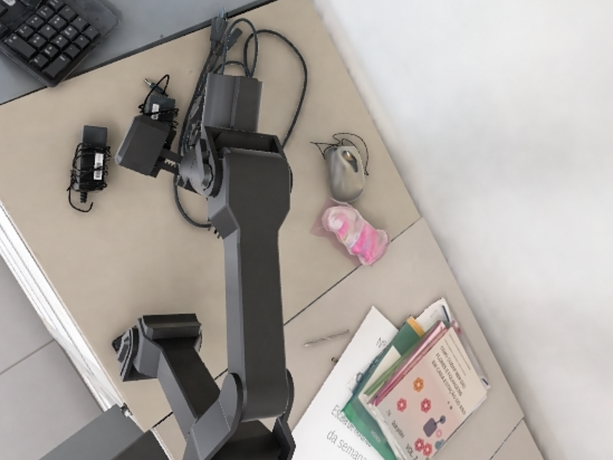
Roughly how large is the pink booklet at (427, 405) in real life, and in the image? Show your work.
True size ≈ 20.5 cm
Endpoints: (395, 440), (470, 361)
Apparent size = sqrt((470 - 395)^2 + (440 - 361)^2) = 109 px
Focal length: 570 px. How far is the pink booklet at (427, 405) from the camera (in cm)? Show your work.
Distance from the camera = focal length * true size / apparent size = 570 * 20.5 / 109 = 107.2 cm
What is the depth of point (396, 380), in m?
0.991
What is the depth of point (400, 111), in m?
1.031
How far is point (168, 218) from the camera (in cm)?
85.5
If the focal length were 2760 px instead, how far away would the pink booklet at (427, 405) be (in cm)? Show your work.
Distance from the camera = focal length * true size / apparent size = 2760 * 20.5 / 109 = 519.1 cm
